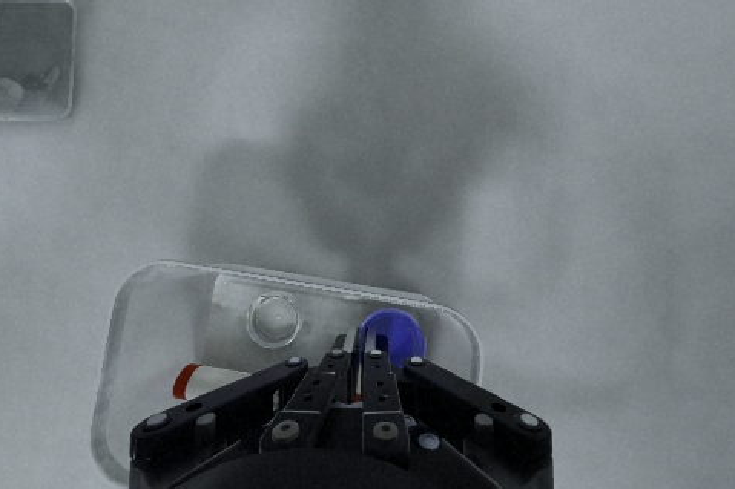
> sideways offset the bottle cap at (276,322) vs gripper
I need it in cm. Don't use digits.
left by five centimetres
